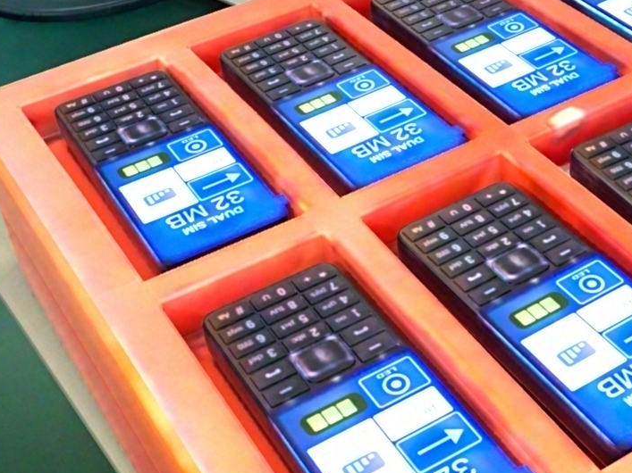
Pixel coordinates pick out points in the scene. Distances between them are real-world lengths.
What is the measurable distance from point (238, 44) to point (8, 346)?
0.511ft

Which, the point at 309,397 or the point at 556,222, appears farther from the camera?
the point at 556,222

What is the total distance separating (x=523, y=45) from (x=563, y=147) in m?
0.062

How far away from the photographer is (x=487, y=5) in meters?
0.487

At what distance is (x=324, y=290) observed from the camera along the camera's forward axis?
0.362 m

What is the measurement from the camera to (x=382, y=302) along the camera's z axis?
1.167 feet

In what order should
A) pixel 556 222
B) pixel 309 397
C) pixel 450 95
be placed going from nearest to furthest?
1. pixel 309 397
2. pixel 556 222
3. pixel 450 95

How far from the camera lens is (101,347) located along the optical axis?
1.187ft

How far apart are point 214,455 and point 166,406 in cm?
2.4

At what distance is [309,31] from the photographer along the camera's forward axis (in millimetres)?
483

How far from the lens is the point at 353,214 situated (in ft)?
1.270

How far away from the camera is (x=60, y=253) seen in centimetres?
38.7

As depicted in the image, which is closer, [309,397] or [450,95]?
[309,397]

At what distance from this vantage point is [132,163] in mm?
425

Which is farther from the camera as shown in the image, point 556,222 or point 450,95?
point 450,95

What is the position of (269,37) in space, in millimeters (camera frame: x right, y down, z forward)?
(-19, -82, 482)

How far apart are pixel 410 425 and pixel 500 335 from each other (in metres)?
0.043

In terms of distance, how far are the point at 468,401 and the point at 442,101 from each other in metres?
0.145

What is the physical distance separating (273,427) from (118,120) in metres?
0.166

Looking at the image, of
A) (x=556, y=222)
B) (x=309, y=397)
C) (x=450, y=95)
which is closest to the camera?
(x=309, y=397)

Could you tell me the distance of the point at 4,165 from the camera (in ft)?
1.411

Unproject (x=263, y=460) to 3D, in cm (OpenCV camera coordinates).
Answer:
(-1.4, 6.0, 31.4)

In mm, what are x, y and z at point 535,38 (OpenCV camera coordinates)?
(88, -79, 465)
